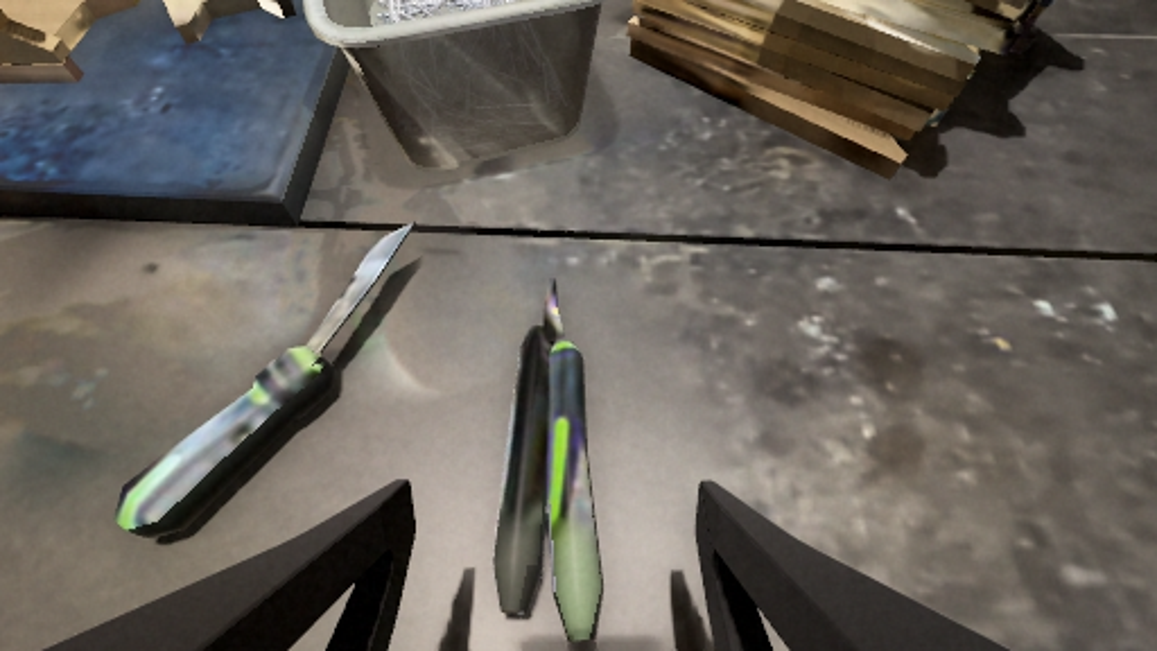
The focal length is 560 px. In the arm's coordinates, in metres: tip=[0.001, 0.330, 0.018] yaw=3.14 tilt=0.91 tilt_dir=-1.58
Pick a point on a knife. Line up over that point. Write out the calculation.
Knife: pixel (161, 496)
Spot straight below the gripper: (560, 546)
Gap right in the picture ≈ -0.123 m
Gap up in the picture ≈ 0.014 m
Picture right, in the arm's axes = (cos(yaw), sin(yaw)) = (cos(3.14), sin(3.14)) = (-1.000, 0.002)
Picture up, in the arm's axes = (-sin(yaw), cos(yaw)) = (-0.002, -1.000)
Move = gap right · picture right + gap up · picture up = -0.123 · (-1.000, 0.002) + 0.014 · (-0.002, -1.000) = (0.123, -0.014) m
New position = tip + move = (0.001, 0.330) + (0.123, -0.014) = (0.124, 0.316) m
Distance to move = √(0.123² + (-0.014)²) = 0.124 m
Lined up before the move (within 0.02 m)? 0.124 ≥ 0.02, so no
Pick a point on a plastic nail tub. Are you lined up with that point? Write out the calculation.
Plastic nail tub: pixel (444, 111)
Spot straight below the gripper: (560, 546)
Gap right in the picture ≈ -0.053 m
Gap up in the picture ≈ 0.176 m
Picture right, in the arm's axes = (cos(yaw), sin(yaw)) = (cos(3.14), sin(3.14)) = (-1.000, 0.002)
Picture up, in the arm's axes = (-sin(yaw), cos(yaw)) = (-0.002, -1.000)
Move = gap right · picture right + gap up · picture up = -0.053 · (-1.000, 0.002) + 0.176 · (-0.002, -1.000) = (0.053, -0.176) m
New position = tip + move = (0.001, 0.330) + (0.053, -0.176) = (0.054, 0.154) m
Distance to move = √(0.053² + (-0.176)²) = 0.184 m
Lined up (within 0.02 m)? 0.184 ≥ 0.02, so no
